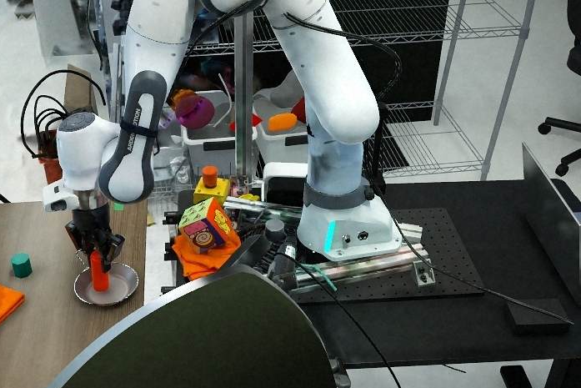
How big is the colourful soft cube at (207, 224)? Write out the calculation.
True size ≈ 10.7 cm
Endpoints: (184, 236), (226, 215)
Size in pixels = √((226 - 184)² + (236 - 215)²) = 47 px
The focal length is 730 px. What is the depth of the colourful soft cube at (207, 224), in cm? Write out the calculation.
Distance = focal length · true size / size in pixels = 730 · 10.7 / 47 = 166.2 cm
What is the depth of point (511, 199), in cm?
182.6
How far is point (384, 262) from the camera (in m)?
1.551
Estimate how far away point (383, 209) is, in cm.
153.9
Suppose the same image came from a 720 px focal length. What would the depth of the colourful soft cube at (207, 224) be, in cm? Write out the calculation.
Distance = focal length · true size / size in pixels = 720 · 10.7 / 47 = 163.9 cm
